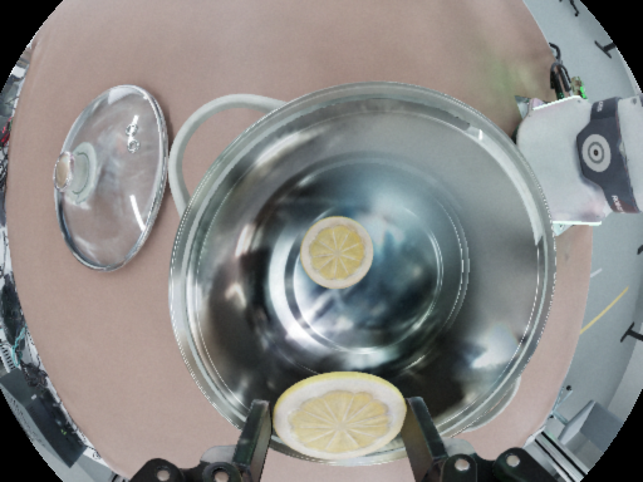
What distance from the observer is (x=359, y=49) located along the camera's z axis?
21.1cm

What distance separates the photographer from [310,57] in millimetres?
211

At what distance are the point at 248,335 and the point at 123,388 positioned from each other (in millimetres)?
312

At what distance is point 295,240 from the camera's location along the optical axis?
19.4 centimetres

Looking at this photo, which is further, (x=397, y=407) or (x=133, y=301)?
(x=133, y=301)

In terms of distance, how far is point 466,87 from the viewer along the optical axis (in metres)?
0.219

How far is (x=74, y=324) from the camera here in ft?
0.761

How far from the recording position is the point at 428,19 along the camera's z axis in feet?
0.676

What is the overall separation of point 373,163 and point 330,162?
3.5 cm

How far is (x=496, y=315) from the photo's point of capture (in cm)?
16.0

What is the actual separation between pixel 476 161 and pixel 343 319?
160 mm

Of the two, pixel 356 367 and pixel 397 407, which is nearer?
pixel 397 407

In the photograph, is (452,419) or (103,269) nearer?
(452,419)

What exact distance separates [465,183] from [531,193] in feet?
0.178

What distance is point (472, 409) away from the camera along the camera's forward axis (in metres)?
0.131

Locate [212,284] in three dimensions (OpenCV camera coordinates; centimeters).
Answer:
(-6.4, 2.5, 13.2)

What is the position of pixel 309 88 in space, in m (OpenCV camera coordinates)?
(-0.012, -0.156, 0.215)
